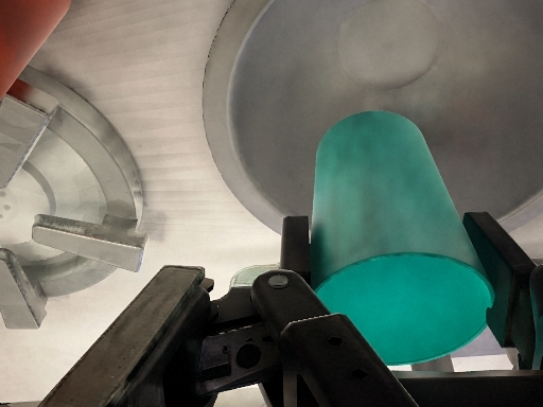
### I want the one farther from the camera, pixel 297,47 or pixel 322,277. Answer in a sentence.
Pixel 297,47 is deeper.

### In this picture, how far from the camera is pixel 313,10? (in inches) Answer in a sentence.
Its depth is about 10.0 inches.

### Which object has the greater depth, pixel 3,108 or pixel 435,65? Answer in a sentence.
The more distant is pixel 435,65.

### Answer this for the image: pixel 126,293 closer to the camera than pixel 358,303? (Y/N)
N

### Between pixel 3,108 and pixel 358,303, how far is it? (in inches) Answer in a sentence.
It's about 5.4 inches.

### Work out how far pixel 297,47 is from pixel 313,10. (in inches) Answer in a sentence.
That's roughly 0.7 inches.

